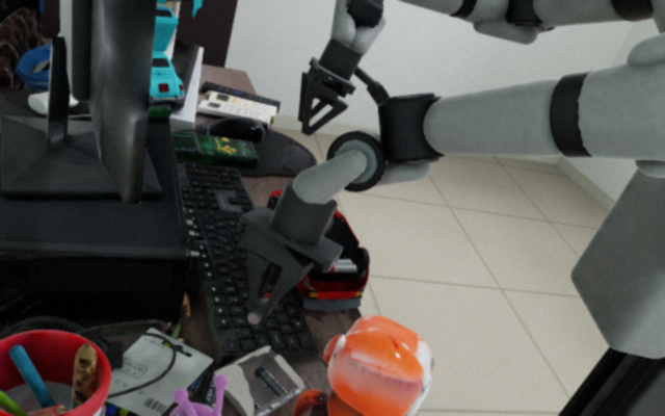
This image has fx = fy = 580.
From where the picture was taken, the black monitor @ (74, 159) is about 0.706 metres away.
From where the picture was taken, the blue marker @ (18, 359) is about 0.434 metres away.
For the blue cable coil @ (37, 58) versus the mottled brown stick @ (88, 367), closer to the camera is the mottled brown stick.
